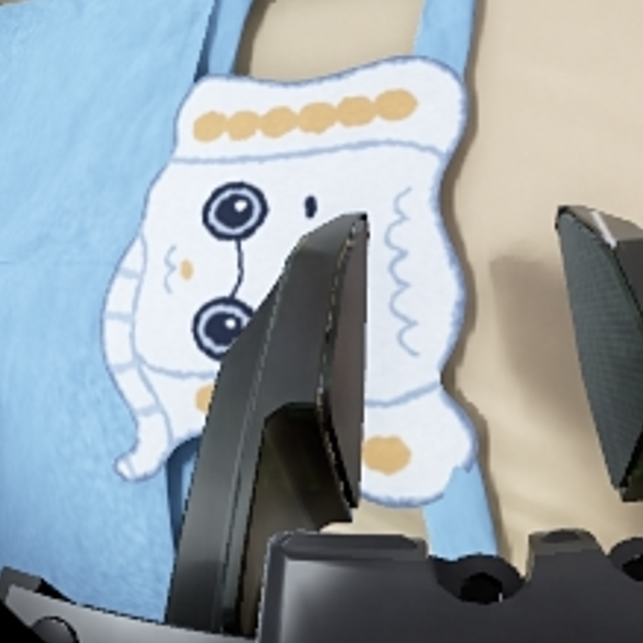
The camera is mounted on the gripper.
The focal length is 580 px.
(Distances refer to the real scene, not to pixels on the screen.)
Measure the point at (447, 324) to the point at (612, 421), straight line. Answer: ~2.4 inches
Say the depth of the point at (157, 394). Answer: Maybe 5.9 inches.
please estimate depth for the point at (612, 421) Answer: It's 2.9 inches away.
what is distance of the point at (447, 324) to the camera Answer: Somewhere near 5.2 inches.
